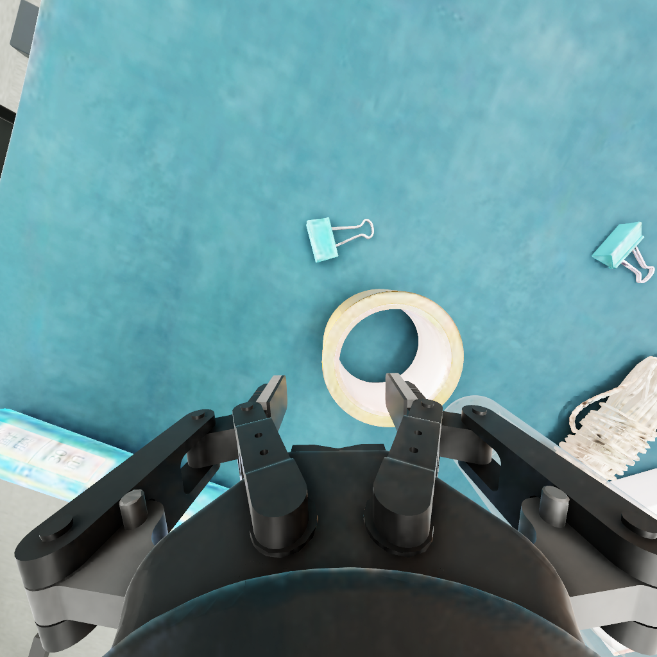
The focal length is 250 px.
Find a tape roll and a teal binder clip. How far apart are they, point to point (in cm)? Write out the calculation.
Tape roll: at (427, 371), depth ≈ 20.2 cm
Teal binder clip: at (326, 246), depth ≈ 20.5 cm
Offset in the image plane ≈ 13.2 cm
Depth offset = 20.5 − 20.2 = 0.3 cm
Total distance = √(offset in the image plane² + depth offset²) = √(13.2² + 0.3²) = 13.2 cm
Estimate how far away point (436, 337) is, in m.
0.185
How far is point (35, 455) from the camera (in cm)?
20.5
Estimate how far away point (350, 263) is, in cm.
21.7
